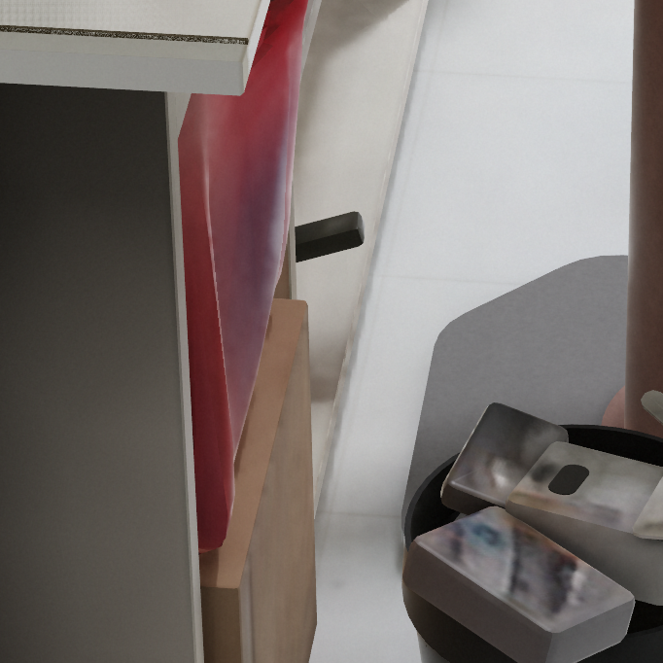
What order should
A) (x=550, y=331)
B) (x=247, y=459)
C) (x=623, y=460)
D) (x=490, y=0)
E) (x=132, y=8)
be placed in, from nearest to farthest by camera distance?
(x=132, y=8), (x=247, y=459), (x=623, y=460), (x=550, y=331), (x=490, y=0)

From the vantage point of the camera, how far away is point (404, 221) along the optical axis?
131.74 inches

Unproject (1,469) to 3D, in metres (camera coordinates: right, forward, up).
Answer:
(-0.182, 2.314, -0.076)

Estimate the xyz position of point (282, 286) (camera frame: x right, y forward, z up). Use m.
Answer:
(-0.031, 2.690, 0.029)

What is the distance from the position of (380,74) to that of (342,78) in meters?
0.030

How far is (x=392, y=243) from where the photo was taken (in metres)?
3.321

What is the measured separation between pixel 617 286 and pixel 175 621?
0.934 meters

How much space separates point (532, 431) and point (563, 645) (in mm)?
208

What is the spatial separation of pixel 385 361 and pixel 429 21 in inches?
19.46

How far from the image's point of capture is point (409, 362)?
3191 mm

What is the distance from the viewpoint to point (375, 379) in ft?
10.411

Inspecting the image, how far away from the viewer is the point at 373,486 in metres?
3.066

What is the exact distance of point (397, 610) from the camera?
9.675 ft

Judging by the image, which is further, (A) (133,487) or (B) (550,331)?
(B) (550,331)

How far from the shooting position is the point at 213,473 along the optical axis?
2361 mm

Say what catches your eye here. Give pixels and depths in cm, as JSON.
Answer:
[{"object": "discarded packaging", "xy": [476, 572], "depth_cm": 252.9}, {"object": "black rectangular bar", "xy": [309, 247], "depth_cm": 294.8}]

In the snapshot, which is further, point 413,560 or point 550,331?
point 550,331

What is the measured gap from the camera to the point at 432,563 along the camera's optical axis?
8.332 ft
